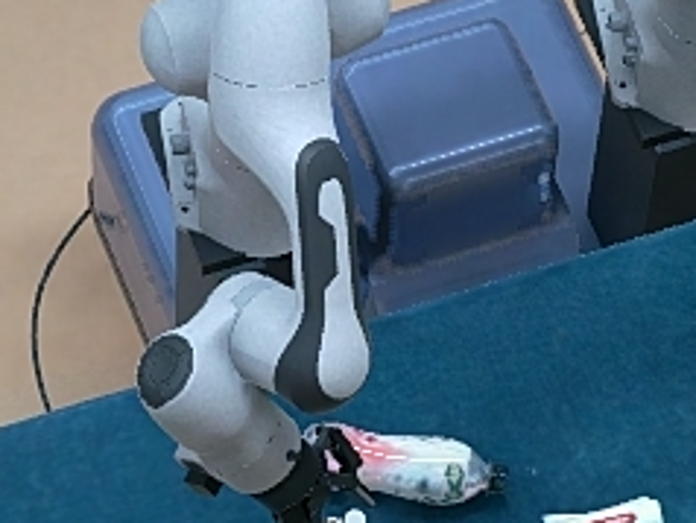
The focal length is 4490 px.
Measured from the camera, the spot at (x=437, y=109) is 4.83 m away.
The spot at (x=615, y=62) is at a depth of 4.87 m.
Measured from the camera, the spot at (x=457, y=226) is 4.90 m away.
The spot at (x=486, y=150) has a depth from the camera of 4.81 m.
